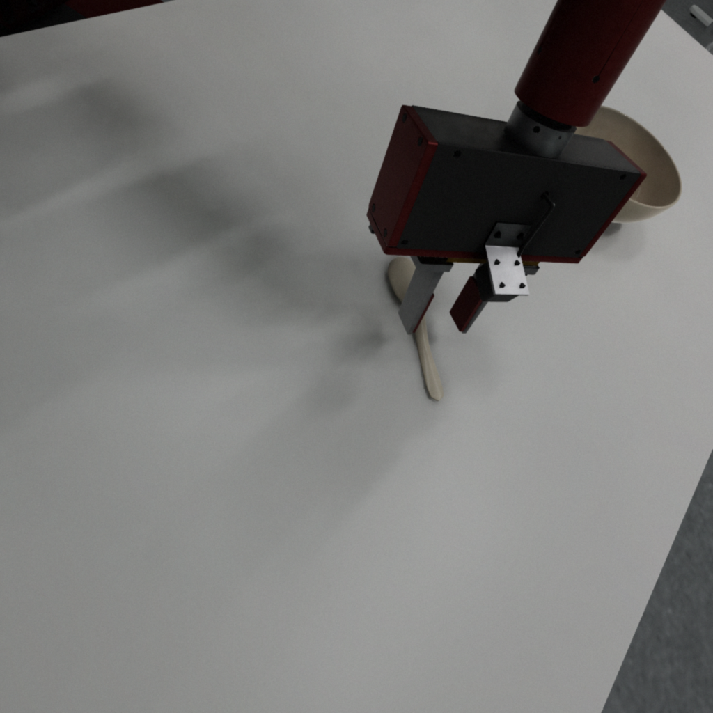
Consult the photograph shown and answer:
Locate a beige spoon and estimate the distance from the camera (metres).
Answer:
(432, 376), 0.413 metres

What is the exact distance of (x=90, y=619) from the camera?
0.897 feet

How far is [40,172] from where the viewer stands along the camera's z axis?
0.377 metres

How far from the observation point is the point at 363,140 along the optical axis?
0.512m

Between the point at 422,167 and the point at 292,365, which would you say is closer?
the point at 422,167

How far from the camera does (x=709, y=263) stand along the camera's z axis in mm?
631

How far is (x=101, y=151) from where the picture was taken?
1.320 ft

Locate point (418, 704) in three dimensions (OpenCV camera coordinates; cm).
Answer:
(3.9, 22.0, 30.9)

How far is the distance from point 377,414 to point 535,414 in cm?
15.2

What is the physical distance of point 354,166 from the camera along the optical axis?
49.2 cm

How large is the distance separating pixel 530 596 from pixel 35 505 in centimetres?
33.9

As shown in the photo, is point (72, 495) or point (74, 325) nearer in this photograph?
point (72, 495)

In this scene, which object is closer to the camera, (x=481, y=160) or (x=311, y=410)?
(x=481, y=160)

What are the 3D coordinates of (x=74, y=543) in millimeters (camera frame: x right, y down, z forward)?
(-164, 109, 286)

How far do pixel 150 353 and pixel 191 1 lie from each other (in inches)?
16.06

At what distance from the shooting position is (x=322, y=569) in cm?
32.4

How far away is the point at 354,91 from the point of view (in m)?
0.541

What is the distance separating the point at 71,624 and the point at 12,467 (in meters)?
0.097
